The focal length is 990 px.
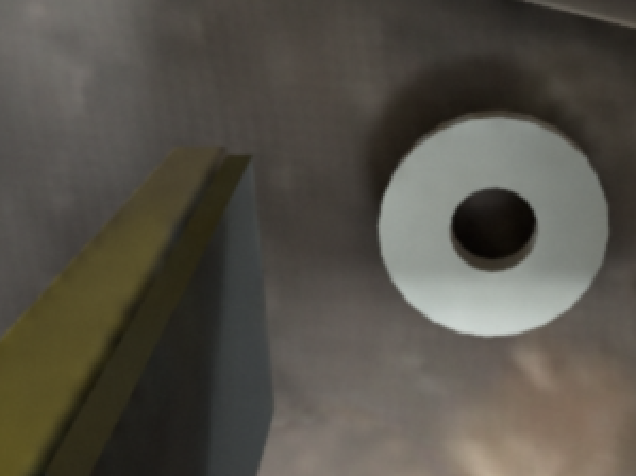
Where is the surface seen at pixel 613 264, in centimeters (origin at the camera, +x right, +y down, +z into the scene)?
(3.6, 0.3, 11.7)

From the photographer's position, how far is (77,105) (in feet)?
0.39

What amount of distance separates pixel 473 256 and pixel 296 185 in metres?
0.02

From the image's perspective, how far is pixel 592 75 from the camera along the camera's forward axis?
0.11m

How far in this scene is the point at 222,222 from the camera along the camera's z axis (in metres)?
0.07

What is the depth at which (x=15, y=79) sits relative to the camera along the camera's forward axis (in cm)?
12.0

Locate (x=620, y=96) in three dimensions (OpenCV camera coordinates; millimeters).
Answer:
(35, -16, 111)

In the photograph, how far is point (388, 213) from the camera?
0.11m

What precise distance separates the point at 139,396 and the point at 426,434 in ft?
0.26

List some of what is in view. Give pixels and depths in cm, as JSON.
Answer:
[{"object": "light grey washer", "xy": [413, 190], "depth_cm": 11.2}]

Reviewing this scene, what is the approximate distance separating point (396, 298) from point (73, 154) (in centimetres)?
4.2

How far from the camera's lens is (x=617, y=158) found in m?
0.11

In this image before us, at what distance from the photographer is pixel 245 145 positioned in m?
0.12

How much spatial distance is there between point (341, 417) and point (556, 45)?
0.05 metres

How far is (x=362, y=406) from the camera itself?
12.7cm
